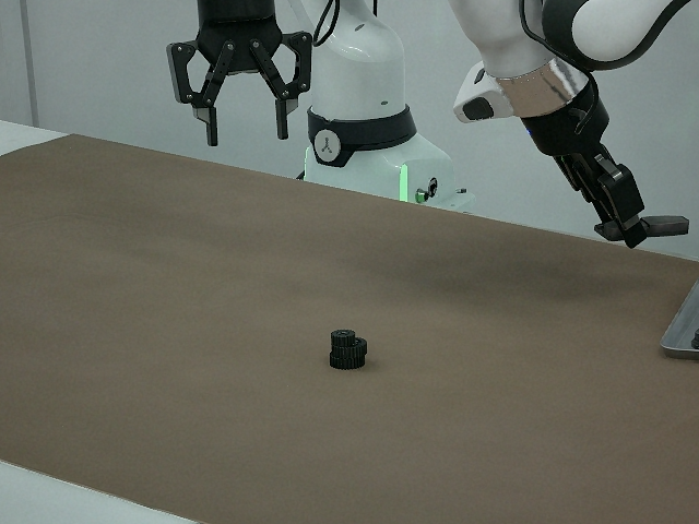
Query: The small black gear at (348,336) is how far from the camera? Measure in metres.
Result: 2.54
Query: Can you measure the spot at (36,498) to the small black gear at (348,336)? Measure in metres.
Result: 0.39
Query: depth from camera for the spot at (594,353)
Measure in metres.
Result: 2.57
Query: Nearer to camera: the spot at (228,171), or the spot at (36,498)?
Result: spot at (36,498)
Query: Which one is deeper in the image, the spot at (151,240) or the spot at (284,517)?
Result: spot at (151,240)
Query: Need depth of the spot at (676,392) from the camera. Measure in metres.
Result: 2.47
Query: What distance separates the spot at (676,392) from the spot at (228,171)? Measure in metres.
Result: 0.88
Query: Estimate the distance from the camera to the spot at (458,213). Measure in metres.
Result: 3.02
